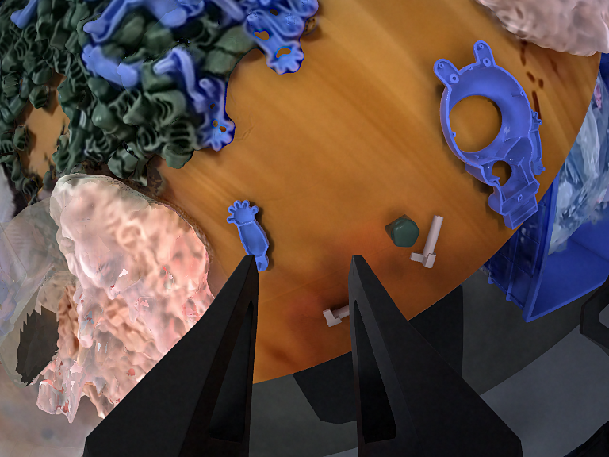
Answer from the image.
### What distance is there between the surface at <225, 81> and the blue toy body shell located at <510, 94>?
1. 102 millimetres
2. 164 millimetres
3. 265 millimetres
2

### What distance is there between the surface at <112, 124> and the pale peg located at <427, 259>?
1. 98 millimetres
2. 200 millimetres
2

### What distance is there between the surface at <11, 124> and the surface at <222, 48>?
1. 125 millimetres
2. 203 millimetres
2

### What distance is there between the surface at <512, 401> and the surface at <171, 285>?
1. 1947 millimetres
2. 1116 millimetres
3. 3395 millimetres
1

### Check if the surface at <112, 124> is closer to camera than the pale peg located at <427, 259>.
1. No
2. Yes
2

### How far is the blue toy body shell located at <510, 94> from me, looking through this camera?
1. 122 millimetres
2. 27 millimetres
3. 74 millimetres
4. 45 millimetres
1

